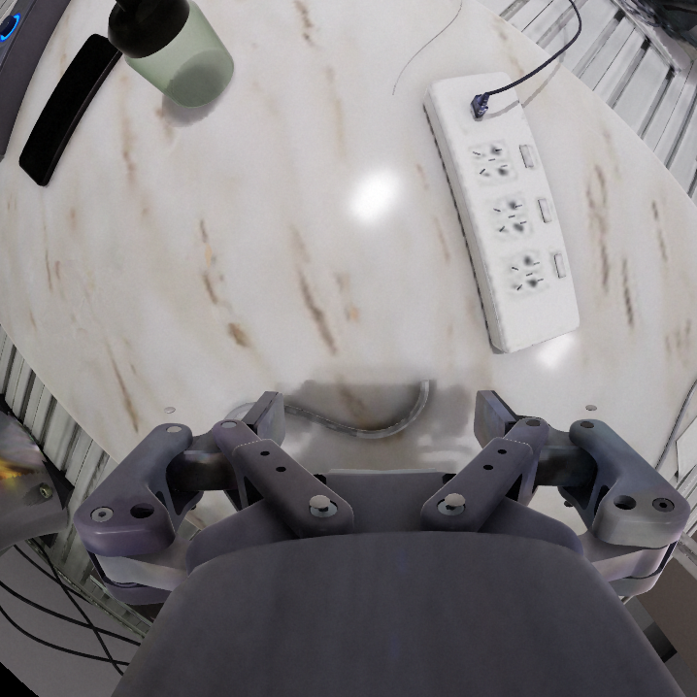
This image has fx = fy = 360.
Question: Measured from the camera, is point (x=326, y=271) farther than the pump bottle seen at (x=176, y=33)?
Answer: yes

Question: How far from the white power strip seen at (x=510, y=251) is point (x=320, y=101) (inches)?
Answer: 7.5 in

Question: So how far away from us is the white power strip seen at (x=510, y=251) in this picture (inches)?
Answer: 9.1 in

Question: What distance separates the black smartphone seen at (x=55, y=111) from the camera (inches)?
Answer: 9.4 in

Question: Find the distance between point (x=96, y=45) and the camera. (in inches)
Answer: 8.6 in

